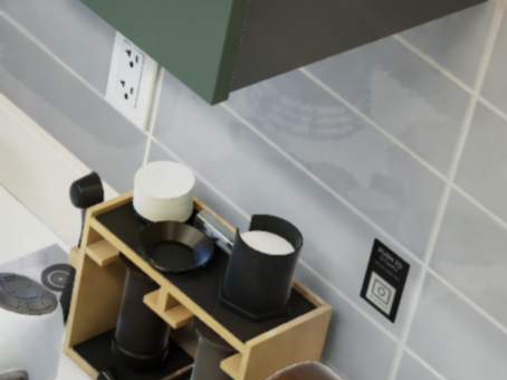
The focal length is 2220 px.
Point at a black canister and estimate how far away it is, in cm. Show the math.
Position in the image: (245, 285)
Edge pixels: (249, 321), (269, 214)
Apparent span = sqrt((269 - 249)^2 + (321 - 214)^2) = 109 px
Physical span ≈ 11.0 cm
Depth = focal length * physical span / apparent span = 2220 * 11.0 / 109 = 224.0 cm
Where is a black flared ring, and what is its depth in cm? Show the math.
Position in the image: (170, 229)
Edge pixels: (136, 247), (213, 247)
Apparent span = 213 - 136 = 77 px
Physical span ≈ 8.1 cm
Depth = focal length * physical span / apparent span = 2220 * 8.1 / 77 = 233.5 cm
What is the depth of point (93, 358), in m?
2.41
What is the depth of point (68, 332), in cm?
240.7
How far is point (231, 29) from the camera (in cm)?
174.7
